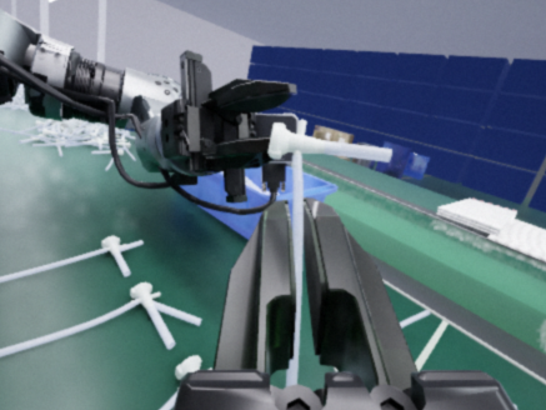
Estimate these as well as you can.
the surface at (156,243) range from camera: 27.3 centimetres.
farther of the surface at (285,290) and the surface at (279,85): The surface at (279,85).
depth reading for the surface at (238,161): 16.3 centimetres.
